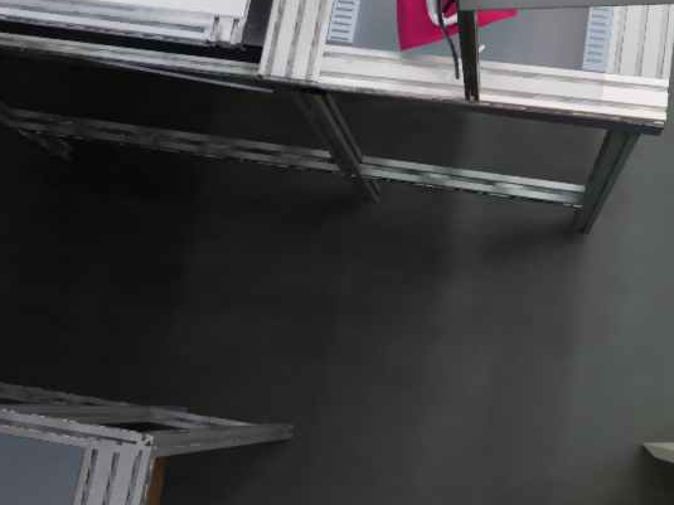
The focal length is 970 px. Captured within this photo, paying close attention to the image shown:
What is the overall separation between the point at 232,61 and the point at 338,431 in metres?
1.044

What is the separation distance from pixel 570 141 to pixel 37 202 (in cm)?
130.0

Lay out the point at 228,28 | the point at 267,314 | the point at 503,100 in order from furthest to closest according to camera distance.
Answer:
the point at 267,314
the point at 228,28
the point at 503,100

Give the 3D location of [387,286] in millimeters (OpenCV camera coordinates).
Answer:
(118, 79, 2267)

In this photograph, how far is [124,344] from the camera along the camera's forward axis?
2.346 meters

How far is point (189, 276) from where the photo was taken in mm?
2347

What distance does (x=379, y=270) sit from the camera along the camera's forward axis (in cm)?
227.5

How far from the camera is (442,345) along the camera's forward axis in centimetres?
222.4

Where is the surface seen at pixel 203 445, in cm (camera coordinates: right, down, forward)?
(-20.8, 30.2, 158.2)

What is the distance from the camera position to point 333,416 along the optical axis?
7.349ft

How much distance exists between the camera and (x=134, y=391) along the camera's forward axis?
2.324 meters

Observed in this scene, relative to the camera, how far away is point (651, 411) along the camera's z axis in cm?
212.6

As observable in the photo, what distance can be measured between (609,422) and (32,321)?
136.4 cm

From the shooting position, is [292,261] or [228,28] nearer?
[228,28]

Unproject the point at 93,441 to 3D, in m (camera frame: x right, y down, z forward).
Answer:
(-0.324, 0.252, 1.362)

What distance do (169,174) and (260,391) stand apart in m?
0.571

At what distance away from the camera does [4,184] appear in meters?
2.460

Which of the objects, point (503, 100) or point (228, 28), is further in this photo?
point (228, 28)

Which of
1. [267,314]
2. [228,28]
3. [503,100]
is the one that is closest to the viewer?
[503,100]

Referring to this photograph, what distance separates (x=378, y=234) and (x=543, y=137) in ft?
1.497

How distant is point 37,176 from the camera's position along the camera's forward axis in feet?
8.038

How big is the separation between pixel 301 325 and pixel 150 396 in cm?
38.3
